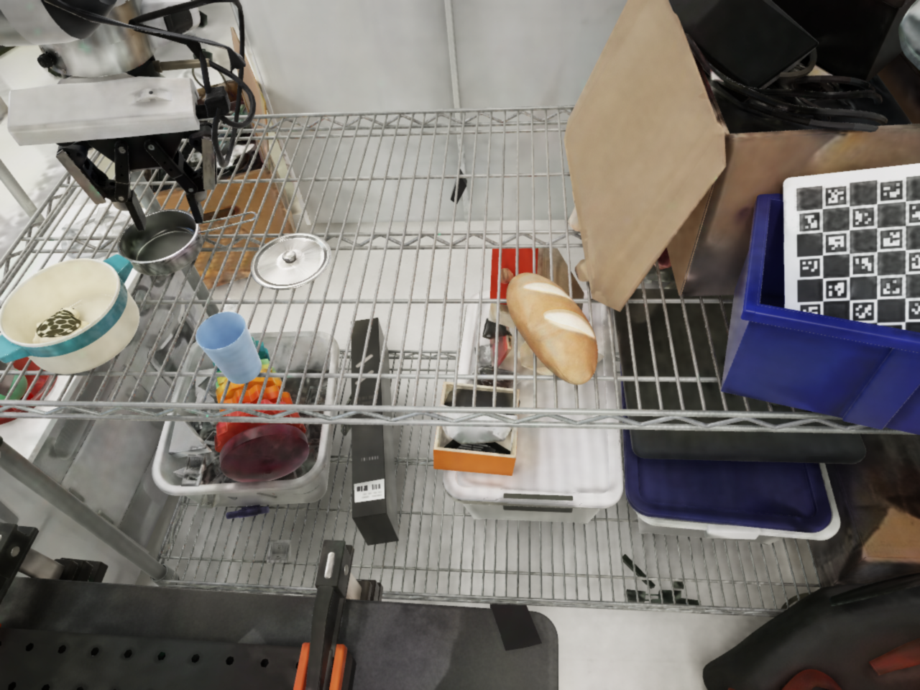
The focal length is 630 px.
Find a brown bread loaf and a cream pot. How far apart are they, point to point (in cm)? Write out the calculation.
Brown bread loaf: pixel (571, 343), depth ≈ 59.4 cm
Cream pot: pixel (72, 281), depth ≈ 72.5 cm
Difference across the image ≈ 55.6 cm
Depth difference = 72.5 - 59.4 = 13.1 cm
Distance = √(difference across the image² + depth difference²) = √(55.6² + 13.1²) = 57.1 cm
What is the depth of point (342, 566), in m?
0.450
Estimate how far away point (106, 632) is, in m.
0.476
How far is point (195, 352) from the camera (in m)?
1.285
